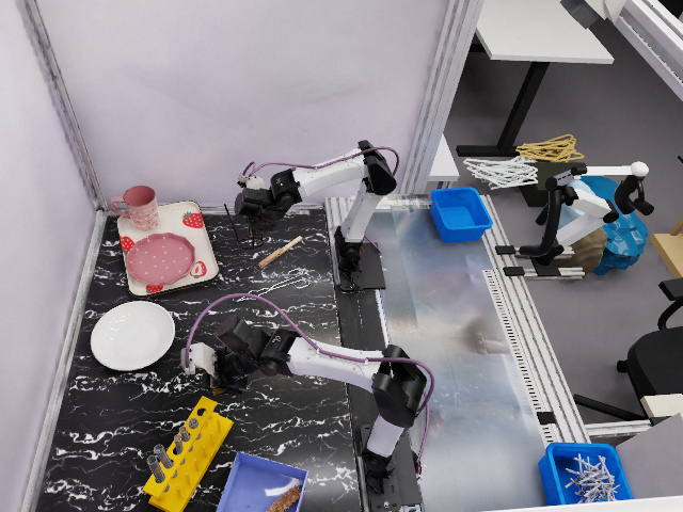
Can you tell how far the blue box at column 260, row 486 is from the camera?
1.18 metres
Edge to edge, how wide is the blue tub at column 458, row 204?
0.18 metres
Can you tell how far the yellow test tube rack at column 187, row 480 is from the camera?
1.13 metres
What is the true 3D distance from the pink round plate at column 168, row 262 to the white round plate at column 120, row 339?
0.27 metres
